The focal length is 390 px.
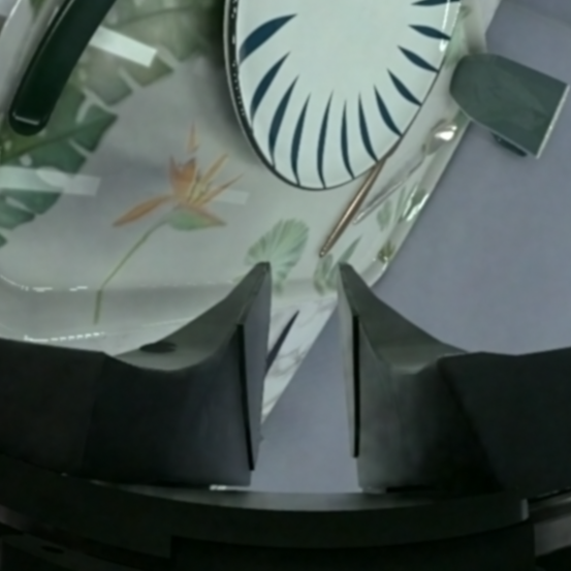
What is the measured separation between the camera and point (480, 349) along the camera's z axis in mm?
420

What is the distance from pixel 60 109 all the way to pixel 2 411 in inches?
4.17

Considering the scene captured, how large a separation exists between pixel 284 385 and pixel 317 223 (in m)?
0.285

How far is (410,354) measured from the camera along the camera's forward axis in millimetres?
67

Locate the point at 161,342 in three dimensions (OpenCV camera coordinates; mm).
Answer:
(-26, 12, 79)

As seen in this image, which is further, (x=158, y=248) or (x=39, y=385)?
(x=158, y=248)

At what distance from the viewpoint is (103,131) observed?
0.389 ft

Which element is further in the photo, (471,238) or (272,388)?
(272,388)

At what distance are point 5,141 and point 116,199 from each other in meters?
0.053

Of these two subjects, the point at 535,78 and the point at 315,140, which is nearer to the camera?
the point at 315,140

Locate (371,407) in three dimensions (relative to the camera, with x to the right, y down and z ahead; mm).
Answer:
(19, 27, 82)

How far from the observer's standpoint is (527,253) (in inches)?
15.31

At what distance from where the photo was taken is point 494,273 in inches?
16.12

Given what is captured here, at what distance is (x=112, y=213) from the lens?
0.471 ft

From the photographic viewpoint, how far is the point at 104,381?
3.5cm

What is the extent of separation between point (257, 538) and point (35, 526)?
27mm

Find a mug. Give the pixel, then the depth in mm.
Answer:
[505,101], 288 mm

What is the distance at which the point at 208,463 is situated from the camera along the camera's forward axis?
6.8cm
